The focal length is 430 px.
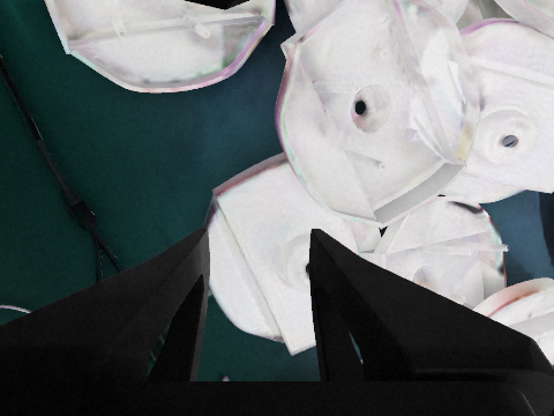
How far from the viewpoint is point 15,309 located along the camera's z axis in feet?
0.79

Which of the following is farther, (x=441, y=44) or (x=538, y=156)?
(x=538, y=156)

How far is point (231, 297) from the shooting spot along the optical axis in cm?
24.3

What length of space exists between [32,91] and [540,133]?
278 millimetres

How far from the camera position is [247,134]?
10.15 inches

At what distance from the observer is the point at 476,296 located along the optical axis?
0.989 feet

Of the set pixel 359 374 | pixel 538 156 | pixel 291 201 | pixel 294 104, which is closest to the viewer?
pixel 359 374

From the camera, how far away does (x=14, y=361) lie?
2.00 inches

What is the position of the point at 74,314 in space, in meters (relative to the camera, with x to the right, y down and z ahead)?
(-0.030, 0.016, 0.063)

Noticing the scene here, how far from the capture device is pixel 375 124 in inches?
9.53

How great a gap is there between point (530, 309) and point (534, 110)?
5.24 inches

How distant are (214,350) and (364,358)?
0.23 m

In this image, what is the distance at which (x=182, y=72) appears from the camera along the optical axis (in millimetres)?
228

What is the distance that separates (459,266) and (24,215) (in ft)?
0.90

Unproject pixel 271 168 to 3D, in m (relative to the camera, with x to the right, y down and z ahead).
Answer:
(-0.003, -0.020, 0.221)

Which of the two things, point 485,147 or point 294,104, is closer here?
point 294,104

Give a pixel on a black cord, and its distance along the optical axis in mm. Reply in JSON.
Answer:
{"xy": [76, 210], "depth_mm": 237}

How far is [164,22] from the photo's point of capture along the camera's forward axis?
0.738 ft
